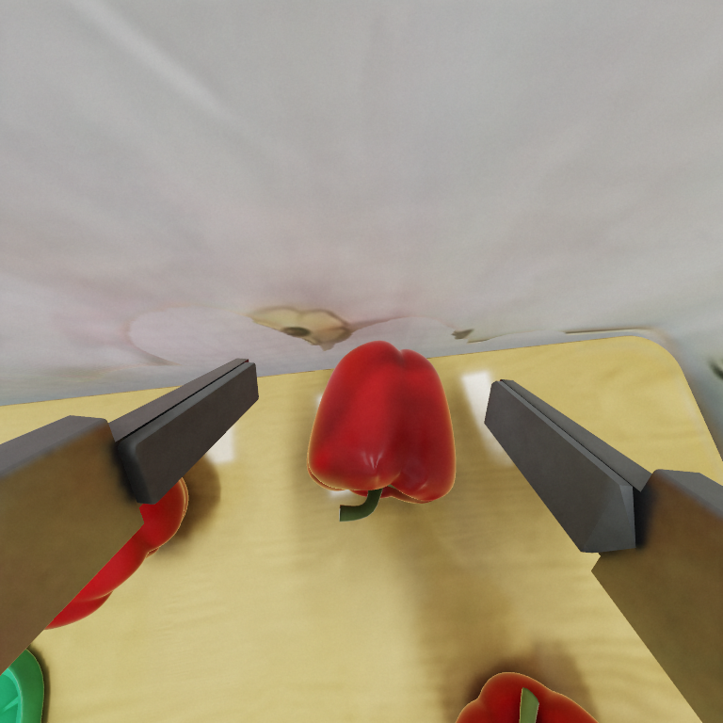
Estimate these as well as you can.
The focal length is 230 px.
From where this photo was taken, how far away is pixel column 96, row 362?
6.0 inches.
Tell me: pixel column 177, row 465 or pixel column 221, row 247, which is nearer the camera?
Pixel column 177, row 465.
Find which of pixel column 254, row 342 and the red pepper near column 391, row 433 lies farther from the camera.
Pixel column 254, row 342.
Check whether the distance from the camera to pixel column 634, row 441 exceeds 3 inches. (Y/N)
Y.
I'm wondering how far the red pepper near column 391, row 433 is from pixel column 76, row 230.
4.3 inches.
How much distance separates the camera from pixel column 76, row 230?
2.4 inches.
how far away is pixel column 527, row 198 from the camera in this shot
2.4 inches.
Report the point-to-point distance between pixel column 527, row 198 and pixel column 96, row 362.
9.6 inches.
